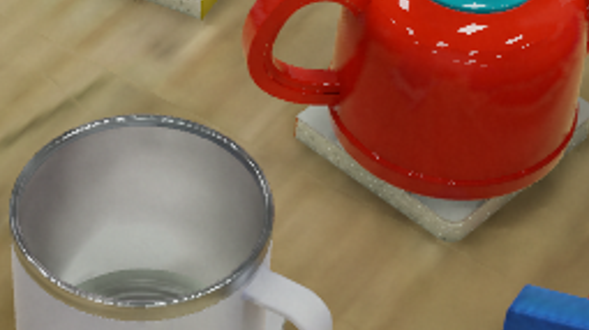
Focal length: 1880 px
Query: What's the camera depth reading for the red teapot at pixel [414, 105]?
a. 75 cm
b. 42 cm
Result: a
Query: Which object has the greater depth, the spot at pixel [472, 165] or the spot at pixel [259, 190]?
a. the spot at pixel [472, 165]
b. the spot at pixel [259, 190]
Result: a
Query: dist the spot at pixel [377, 28] to the red teapot at pixel [414, 105]?
a. 3 cm
b. 10 cm
c. 2 cm
d. 6 cm
Result: a
Query: Is the spot at pixel [135, 135] out past 120 cm from the camera?
a. No
b. Yes
Result: a
Query: What depth would a depth sensor at the camera report for the spot at pixel [135, 47]?
a. 85 cm
b. 60 cm
c. 42 cm
d. 122 cm
Result: a
Query: How far away does the spot at pixel [377, 28] sit from the point where this was shot?
a. 109 cm
b. 74 cm
Result: b
Query: What's the depth to the spot at pixel [144, 190]?
a. 69 cm
b. 121 cm
Result: a
Query: Not the pixel distance, the real one: how far is the spot at pixel [472, 165] from the spot at pixel [144, 190]?
a. 28 cm
b. 15 cm
c. 8 cm
Result: b
